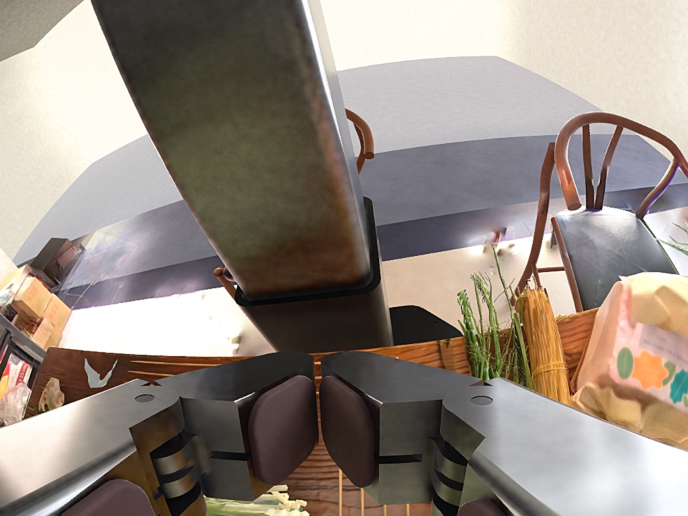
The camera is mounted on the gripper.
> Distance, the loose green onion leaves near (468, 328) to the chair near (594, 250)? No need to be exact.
66 centimetres
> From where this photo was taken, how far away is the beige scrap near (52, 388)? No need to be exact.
24 centimetres
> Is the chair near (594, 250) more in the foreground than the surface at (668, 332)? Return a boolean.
false
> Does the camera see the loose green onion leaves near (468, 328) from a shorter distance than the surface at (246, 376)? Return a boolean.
false
